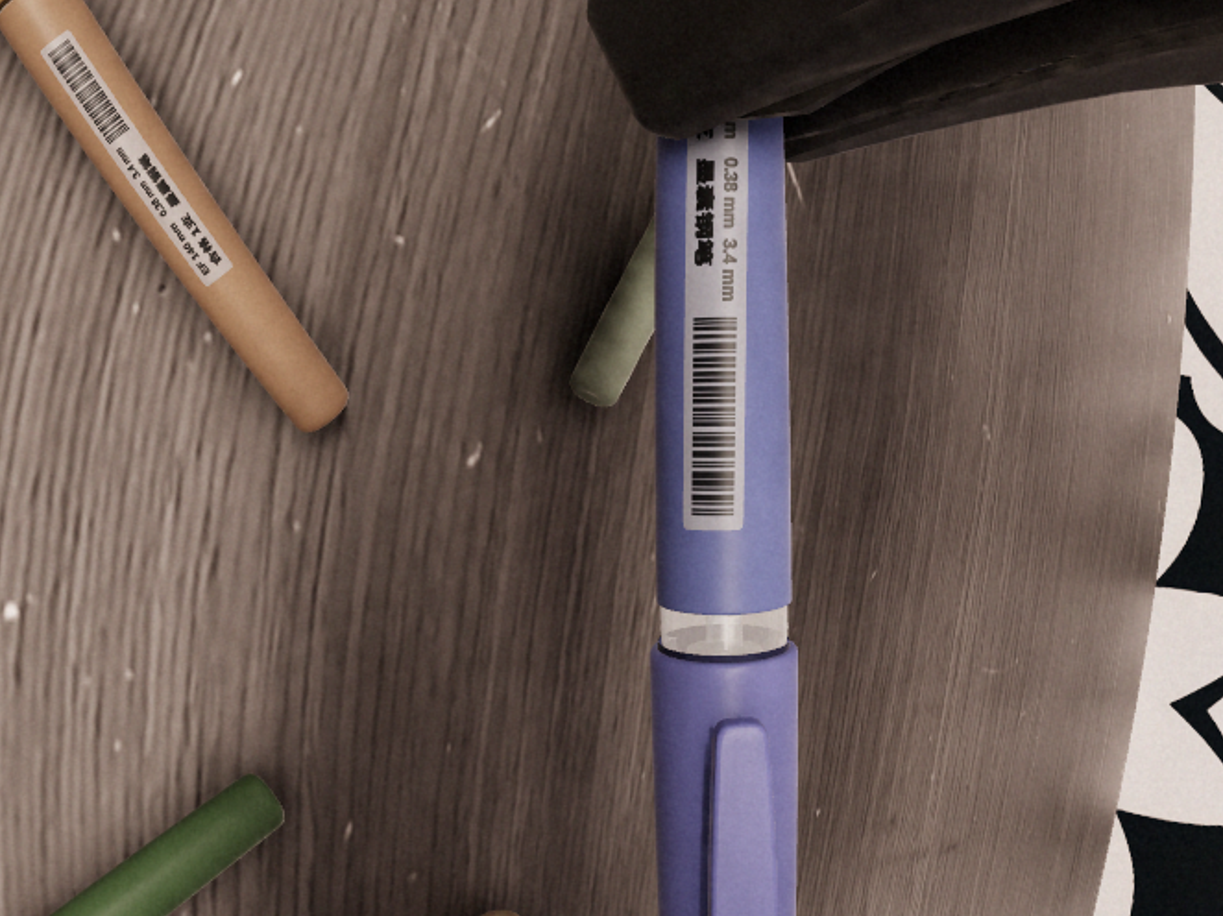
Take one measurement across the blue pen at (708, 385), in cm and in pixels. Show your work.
Real span ≈ 1.1 cm
Opposite edges: (654, 385), (788, 385)
Span in pixels = 788 - 654 = 134 px
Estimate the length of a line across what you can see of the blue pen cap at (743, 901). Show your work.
Real span ≈ 1.3 cm
Opposite edges: (658, 901), (795, 901)
Span in pixels = 795 - 658 = 137 px
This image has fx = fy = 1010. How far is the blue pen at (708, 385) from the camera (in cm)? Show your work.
Depth = focal length · real span / span in pixels = 1010 · 1.1 / 134 = 8.3 cm
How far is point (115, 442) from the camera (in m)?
0.12
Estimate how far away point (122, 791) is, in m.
0.13
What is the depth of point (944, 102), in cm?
7.3
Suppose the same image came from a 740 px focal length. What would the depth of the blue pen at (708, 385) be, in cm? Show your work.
Depth = focal length · real span / span in pixels = 740 · 1.1 / 134 = 6.1 cm
